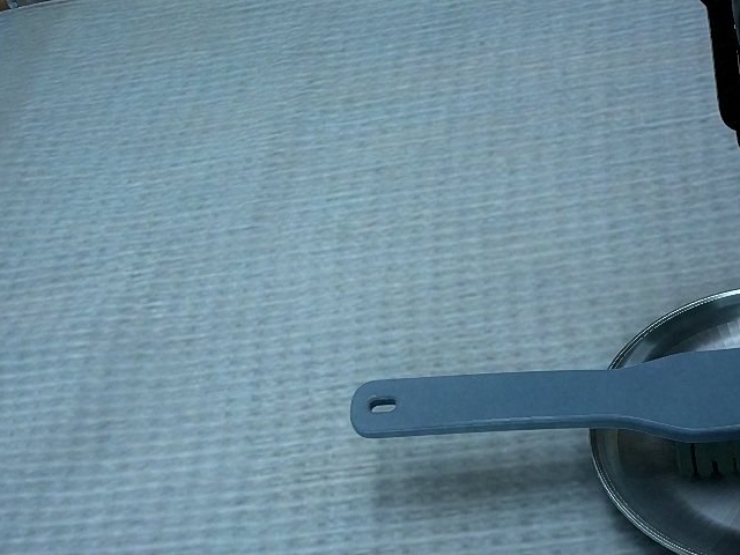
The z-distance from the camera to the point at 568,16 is 79 cm.
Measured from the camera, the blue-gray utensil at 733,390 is 54 cm away.
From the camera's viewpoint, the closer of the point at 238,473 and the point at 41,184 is the point at 238,473.
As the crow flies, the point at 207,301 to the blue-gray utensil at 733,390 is 26 cm.
